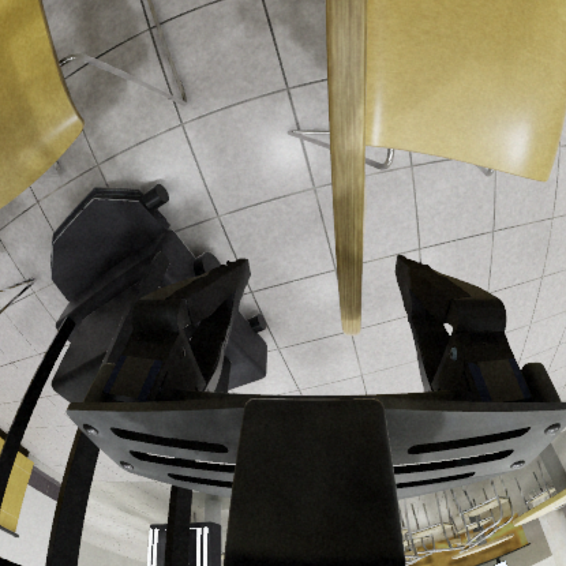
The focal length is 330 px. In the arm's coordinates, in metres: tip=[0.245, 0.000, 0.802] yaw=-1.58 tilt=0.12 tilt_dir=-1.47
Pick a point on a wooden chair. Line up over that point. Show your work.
Wooden chair: at (426, 75)
Spot straight below the gripper: (290, 112)
Gap right in the picture ≈ 0.189 m
Gap up in the picture ≈ 0.106 m
Picture right, in the arm's axes = (cos(yaw), sin(yaw)) = (cos(-1.58), sin(-1.58)) = (-0.009, -1.000)
Picture up, in the arm's axes = (-sin(yaw), cos(yaw)) = (1.000, -0.009)
Move = gap right * picture right + gap up * picture up = 0.189 * (-0.009, -1.000) + 0.106 * (1.000, -0.009) = (0.104, -0.190) m
New position = tip + move = (0.245, 0.000) + (0.104, -0.190) = (0.349, -0.190) m
Distance to move = sqrt(0.104^2 + (-0.190)^2) = 0.217 m
Lined up before the move (within 0.02 m)? 0.217 >= 0.02, so no
